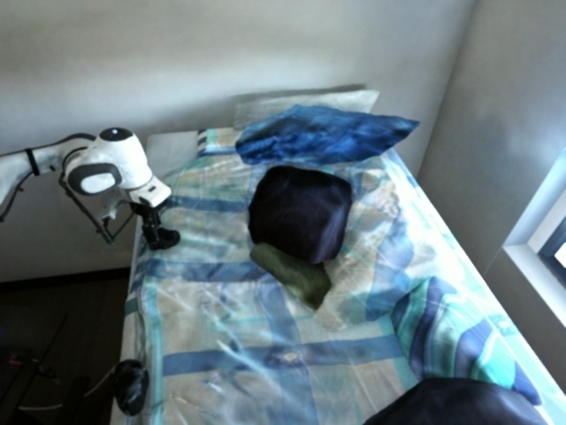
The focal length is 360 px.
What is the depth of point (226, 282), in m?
0.971
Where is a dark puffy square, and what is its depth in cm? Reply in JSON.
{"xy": [299, 220], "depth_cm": 102.5}
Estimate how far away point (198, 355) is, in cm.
83.1
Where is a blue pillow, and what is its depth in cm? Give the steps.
Pixel: (295, 142)
Edges: (242, 133), (403, 139)
Span in the image = √((403 − 242)² + (139 − 133)²) = 161 px
Real span ≈ 62.5 cm
Depth = focal length × real span ÷ span in the image = 360 × 62.5 ÷ 161 = 139.8 cm
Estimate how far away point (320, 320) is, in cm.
89.5
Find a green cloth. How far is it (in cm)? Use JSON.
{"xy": [286, 268], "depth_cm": 96.6}
